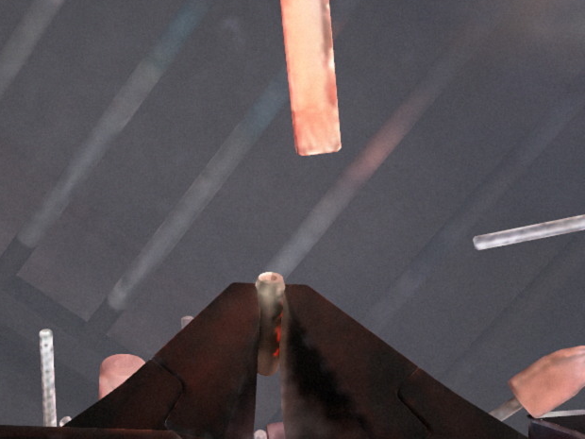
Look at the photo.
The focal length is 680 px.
Q: Tell me the distance from the camera to the salmon-pink stick located at <310, 92>. Use cm. No need to be exact. Format: JSON
A: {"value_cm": 13}
Q: which direction should the robot hand go, and how much, to face the salmon-pink stick located at <310, 92> straight on
Use cm. No need to be exact. Format: JSON Positive means left and up.
A: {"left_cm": -1, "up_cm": 3}
